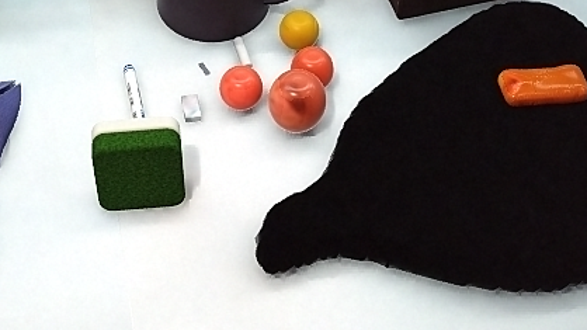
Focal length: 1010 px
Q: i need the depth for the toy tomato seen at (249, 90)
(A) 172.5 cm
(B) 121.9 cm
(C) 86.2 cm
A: B
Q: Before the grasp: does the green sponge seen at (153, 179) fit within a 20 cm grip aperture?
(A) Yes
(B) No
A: A
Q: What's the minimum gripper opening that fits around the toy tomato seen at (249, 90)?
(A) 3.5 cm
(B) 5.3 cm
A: B
